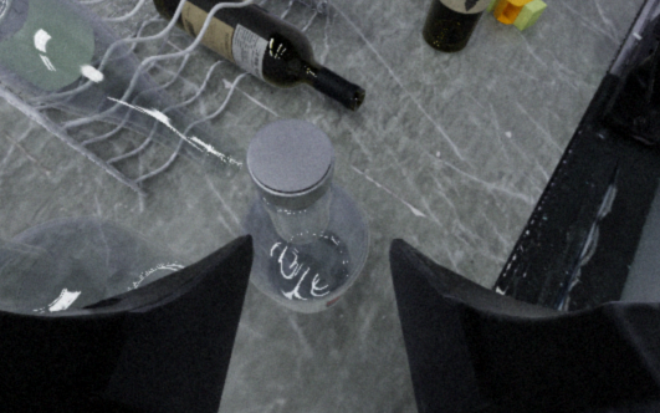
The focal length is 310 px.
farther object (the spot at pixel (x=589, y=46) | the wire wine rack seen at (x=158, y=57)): the spot at pixel (x=589, y=46)
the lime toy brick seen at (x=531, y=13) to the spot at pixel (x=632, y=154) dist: 251 mm
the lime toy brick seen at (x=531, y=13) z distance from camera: 458 mm
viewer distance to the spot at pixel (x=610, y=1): 520 mm
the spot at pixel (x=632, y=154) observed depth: 403 mm
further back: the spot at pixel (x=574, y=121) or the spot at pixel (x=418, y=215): the spot at pixel (x=574, y=121)
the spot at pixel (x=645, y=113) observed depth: 394 mm
